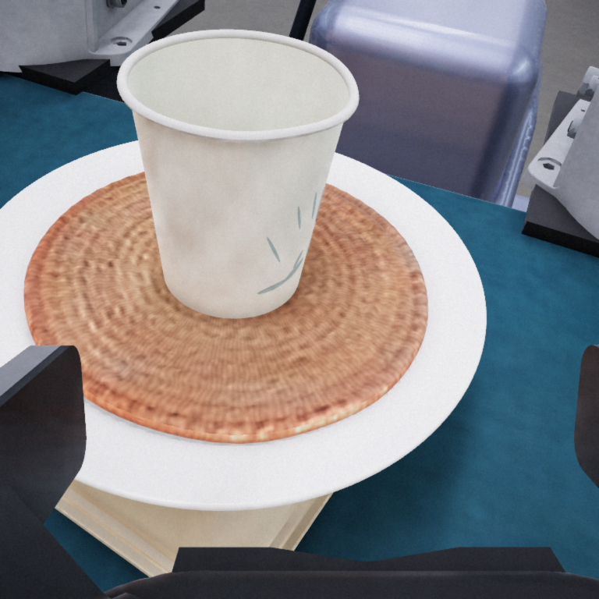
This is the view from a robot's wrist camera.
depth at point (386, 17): 588 mm
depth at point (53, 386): 102 mm
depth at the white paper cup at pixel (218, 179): 200 mm
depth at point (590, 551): 276 mm
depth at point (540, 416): 324 mm
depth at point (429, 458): 300 mm
